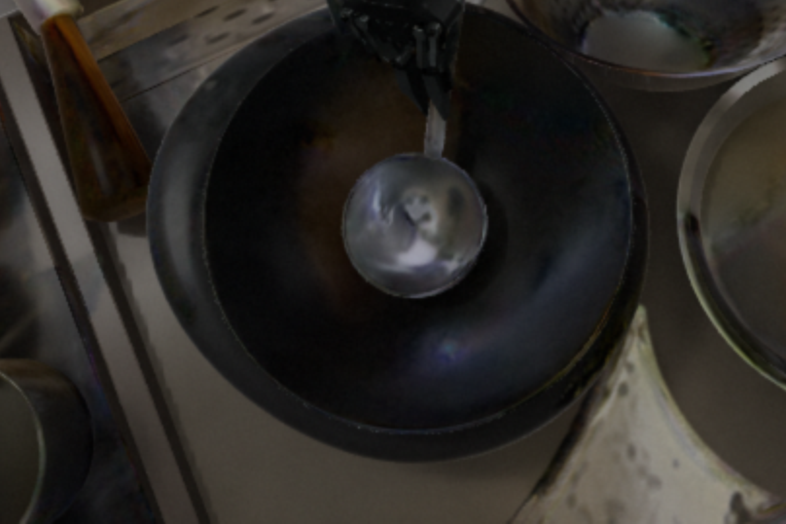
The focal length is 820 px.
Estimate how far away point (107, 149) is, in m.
0.722
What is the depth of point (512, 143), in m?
0.711
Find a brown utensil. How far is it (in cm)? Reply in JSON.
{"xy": [102, 150], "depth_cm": 71.9}
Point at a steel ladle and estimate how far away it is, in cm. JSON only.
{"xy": [405, 250], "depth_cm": 70.3}
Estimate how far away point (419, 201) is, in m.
0.711
